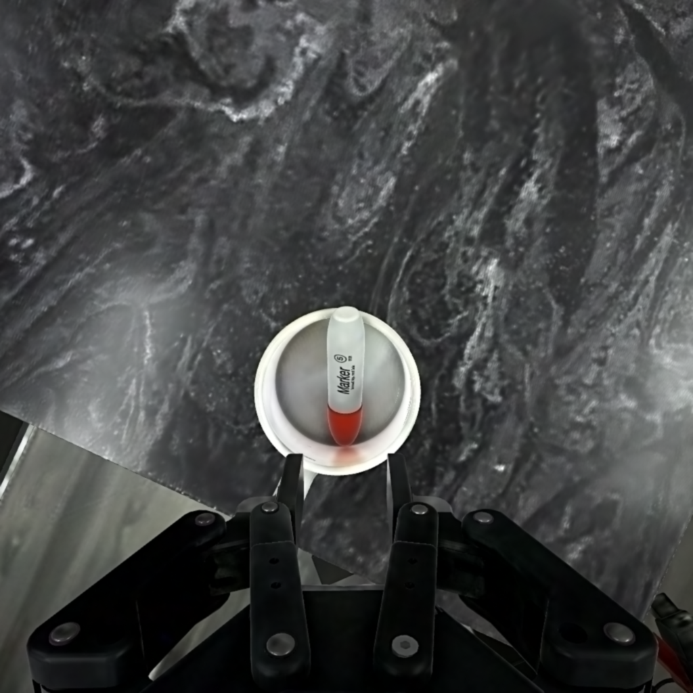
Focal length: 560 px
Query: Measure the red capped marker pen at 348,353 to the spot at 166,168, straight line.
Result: roughly 211mm
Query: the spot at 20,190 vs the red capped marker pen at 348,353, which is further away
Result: I think the spot at 20,190.
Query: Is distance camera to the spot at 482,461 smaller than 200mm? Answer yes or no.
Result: no
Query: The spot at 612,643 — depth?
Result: The camera is 117mm from the spot at 612,643.
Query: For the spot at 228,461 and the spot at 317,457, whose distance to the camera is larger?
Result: Probably the spot at 228,461.
